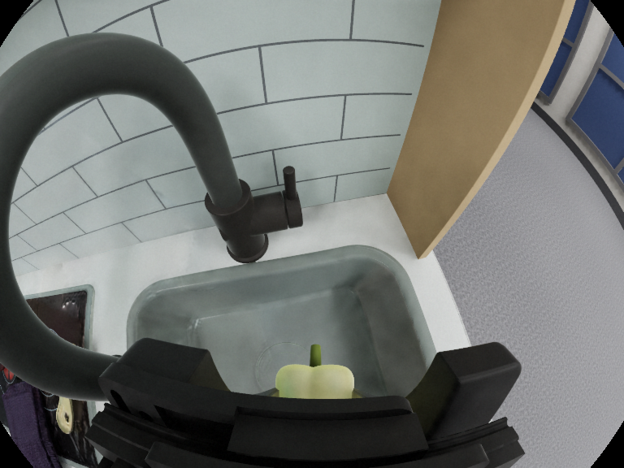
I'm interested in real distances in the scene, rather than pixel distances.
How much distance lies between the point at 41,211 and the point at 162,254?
0.135m

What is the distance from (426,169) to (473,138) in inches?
2.15

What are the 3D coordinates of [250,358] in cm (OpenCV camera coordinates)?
(-6.0, 12.1, 21.8)

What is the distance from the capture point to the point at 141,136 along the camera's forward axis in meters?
0.124

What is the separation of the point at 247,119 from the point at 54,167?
15.3 cm

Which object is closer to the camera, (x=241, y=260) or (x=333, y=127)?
(x=333, y=127)

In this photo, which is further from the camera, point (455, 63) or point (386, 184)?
point (386, 184)

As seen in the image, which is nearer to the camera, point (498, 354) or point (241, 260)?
point (498, 354)

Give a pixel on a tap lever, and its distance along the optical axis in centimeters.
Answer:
(292,192), 16.3 centimeters

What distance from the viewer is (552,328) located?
2.315 feet

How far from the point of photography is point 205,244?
211mm

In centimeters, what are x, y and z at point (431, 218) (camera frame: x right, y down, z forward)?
(8.9, -1.2, 17.1)

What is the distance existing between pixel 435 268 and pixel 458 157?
106 millimetres

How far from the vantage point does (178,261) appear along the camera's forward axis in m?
0.202

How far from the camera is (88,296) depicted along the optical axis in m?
0.173

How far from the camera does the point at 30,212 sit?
0.124 meters

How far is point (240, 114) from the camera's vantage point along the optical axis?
0.136 m

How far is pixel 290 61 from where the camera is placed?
0.114m
